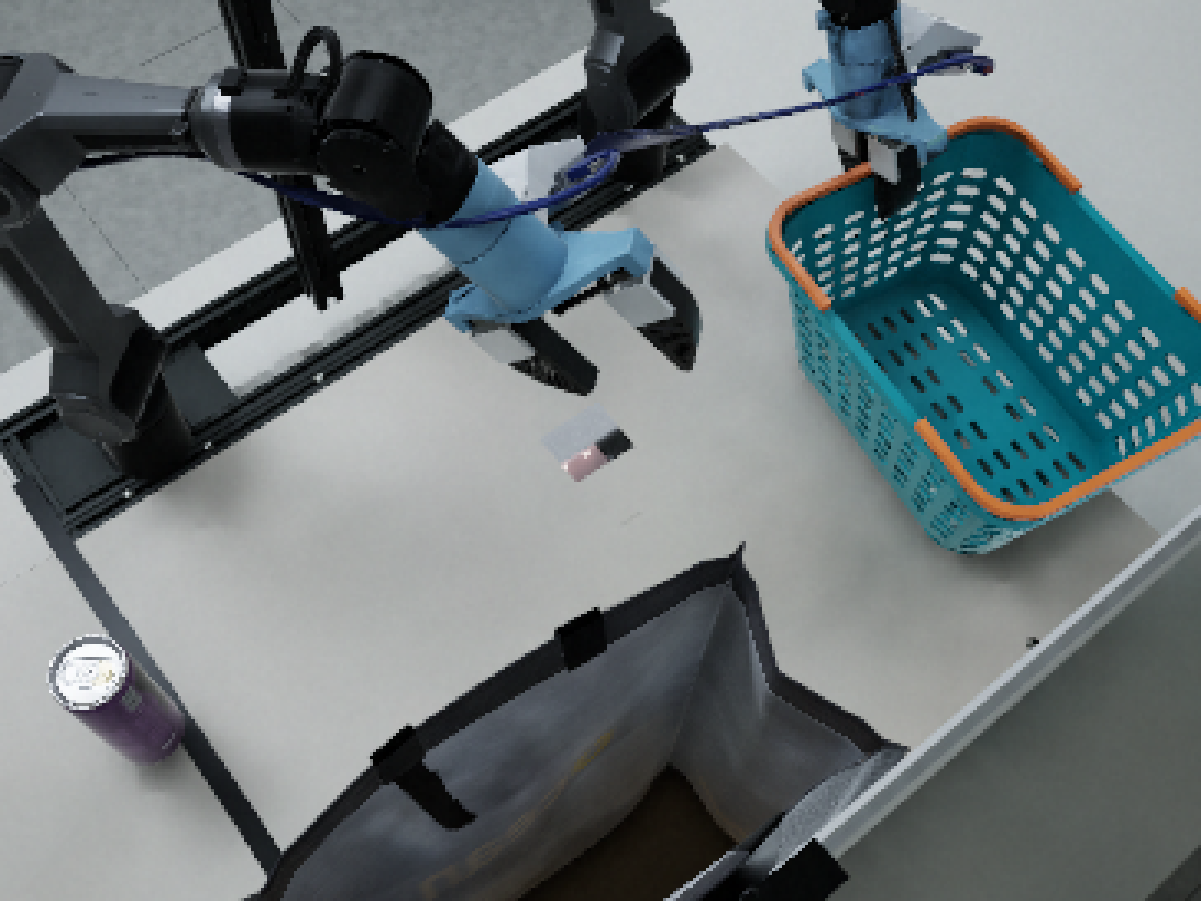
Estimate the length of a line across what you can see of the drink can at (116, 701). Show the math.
True span ≈ 5.4 cm
Edges: (89, 729), (144, 673)
Apparent span = √((144 - 89)² + (729 - 673)²) = 78 px
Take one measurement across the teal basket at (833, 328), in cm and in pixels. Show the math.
True span ≈ 27.6 cm
Edges: (851, 431), (1115, 228)
Apparent span = √((1115 - 851)² + (431 - 228)²) = 333 px
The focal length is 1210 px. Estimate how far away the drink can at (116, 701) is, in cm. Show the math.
Distance = focal length · true span / apparent span = 1210 · 5.4 / 78 = 83.8 cm
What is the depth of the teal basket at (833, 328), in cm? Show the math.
Distance = focal length · true span / apparent span = 1210 · 27.6 / 333 = 100.3 cm
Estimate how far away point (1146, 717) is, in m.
1.114
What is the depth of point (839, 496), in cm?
109.1
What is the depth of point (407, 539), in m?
1.069
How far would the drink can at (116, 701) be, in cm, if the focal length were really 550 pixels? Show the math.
Distance = focal length · true span / apparent span = 550 · 5.4 / 78 = 38.1 cm
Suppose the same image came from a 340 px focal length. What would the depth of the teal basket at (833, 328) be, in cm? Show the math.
Distance = focal length · true span / apparent span = 340 · 27.6 / 333 = 28.2 cm
